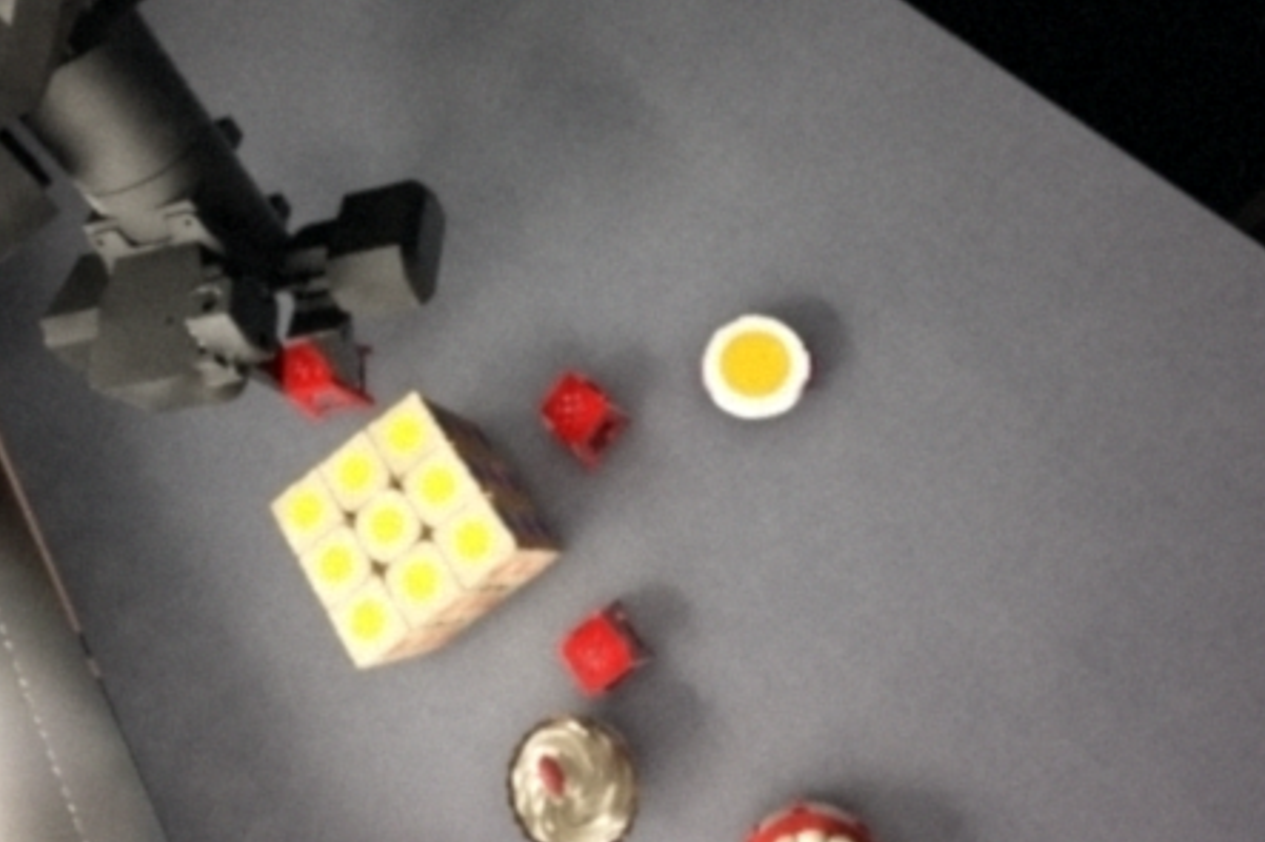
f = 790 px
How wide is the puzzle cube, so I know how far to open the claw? 110 mm
